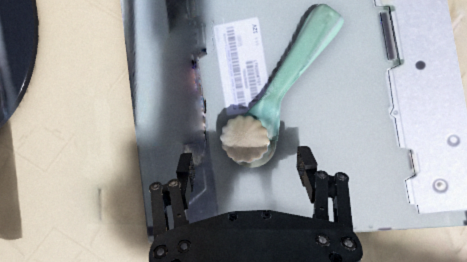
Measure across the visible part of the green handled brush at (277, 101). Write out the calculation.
Actual size ≈ 13.6 cm
Endpoints: (233, 159), (342, 17)
Size in the image = √((342 - 233)² + (159 - 17)²) = 179 px
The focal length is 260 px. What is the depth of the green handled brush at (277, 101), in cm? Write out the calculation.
Depth = focal length · actual size / size in the image = 260 · 13.6 / 179 = 19.8 cm
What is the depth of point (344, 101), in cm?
20.7
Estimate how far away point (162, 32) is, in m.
0.234
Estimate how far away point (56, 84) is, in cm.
25.2
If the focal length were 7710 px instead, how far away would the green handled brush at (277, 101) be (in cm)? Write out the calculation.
Depth = focal length · actual size / size in the image = 7710 · 13.6 / 179 = 585.8 cm
